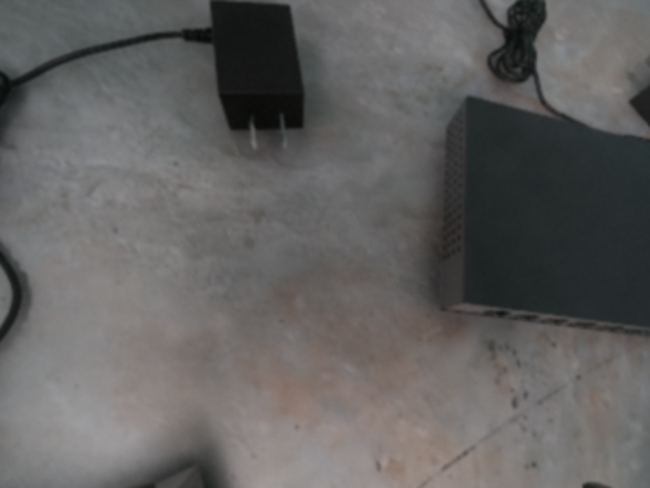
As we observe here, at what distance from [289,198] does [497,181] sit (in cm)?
9.5

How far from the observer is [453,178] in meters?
0.15

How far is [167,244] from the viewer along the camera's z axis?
0.15 m

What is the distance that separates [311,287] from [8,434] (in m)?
0.11

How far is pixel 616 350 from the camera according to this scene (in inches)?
5.61

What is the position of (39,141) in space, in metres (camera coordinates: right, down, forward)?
(-0.114, -0.041, 0.156)

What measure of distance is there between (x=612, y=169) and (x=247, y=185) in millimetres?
178

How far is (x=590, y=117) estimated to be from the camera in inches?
7.31

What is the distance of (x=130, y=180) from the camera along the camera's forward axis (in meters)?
0.15

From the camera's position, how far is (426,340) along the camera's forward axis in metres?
0.14

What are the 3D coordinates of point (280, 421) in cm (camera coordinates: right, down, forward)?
(-1.6, 6.9, 12.8)

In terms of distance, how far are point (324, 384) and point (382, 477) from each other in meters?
0.04

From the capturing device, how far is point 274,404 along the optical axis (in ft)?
0.42

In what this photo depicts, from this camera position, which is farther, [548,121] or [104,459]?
[548,121]

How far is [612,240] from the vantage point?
13.0 centimetres

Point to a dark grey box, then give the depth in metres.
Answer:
[526, 181], 0.136 metres

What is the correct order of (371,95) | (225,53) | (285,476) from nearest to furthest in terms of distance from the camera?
(285,476)
(225,53)
(371,95)

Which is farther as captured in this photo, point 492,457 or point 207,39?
point 207,39
